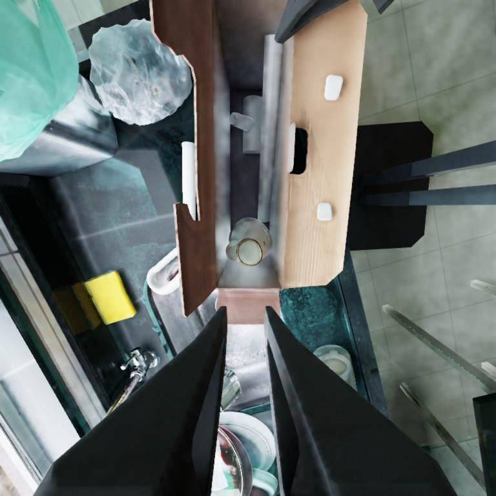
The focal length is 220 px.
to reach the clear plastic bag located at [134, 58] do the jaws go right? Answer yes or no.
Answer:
no
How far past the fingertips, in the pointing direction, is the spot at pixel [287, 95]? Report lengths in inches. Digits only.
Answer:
9.1
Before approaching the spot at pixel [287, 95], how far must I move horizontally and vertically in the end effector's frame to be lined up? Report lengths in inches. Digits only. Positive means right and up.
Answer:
(2.0, 5.0)
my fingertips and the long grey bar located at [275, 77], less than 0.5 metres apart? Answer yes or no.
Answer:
yes
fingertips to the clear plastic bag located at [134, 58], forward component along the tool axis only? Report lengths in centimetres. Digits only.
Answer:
31.5
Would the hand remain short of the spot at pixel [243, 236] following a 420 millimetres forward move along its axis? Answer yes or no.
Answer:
no
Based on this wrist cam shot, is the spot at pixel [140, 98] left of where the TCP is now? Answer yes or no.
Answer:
yes
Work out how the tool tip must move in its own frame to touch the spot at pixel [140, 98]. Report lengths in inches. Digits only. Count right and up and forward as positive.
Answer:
(-6.5, 5.4, 12.9)
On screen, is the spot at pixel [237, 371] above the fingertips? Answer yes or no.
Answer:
no
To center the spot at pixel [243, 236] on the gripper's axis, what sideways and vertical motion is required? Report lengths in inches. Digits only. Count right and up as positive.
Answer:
(-0.1, -1.6)
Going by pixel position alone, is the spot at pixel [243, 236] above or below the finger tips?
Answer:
above
